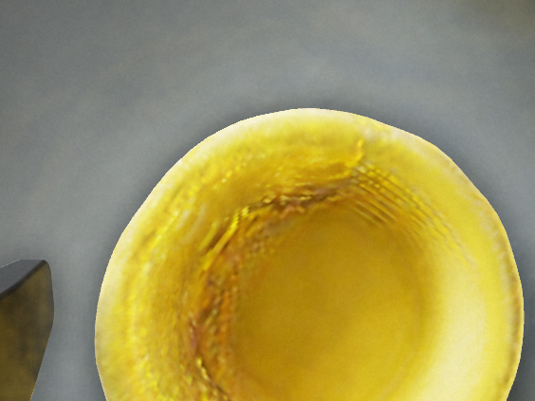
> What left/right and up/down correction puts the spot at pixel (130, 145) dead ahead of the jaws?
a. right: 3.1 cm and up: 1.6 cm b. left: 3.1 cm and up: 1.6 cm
b
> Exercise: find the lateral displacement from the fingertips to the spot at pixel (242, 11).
left: 1.0 cm
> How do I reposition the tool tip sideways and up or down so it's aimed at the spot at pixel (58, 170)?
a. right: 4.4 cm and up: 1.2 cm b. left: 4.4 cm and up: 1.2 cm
b
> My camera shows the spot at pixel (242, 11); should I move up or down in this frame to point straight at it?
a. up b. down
a
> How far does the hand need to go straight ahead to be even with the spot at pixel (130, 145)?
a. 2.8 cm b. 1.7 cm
a
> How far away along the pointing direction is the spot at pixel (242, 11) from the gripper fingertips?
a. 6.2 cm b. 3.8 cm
b
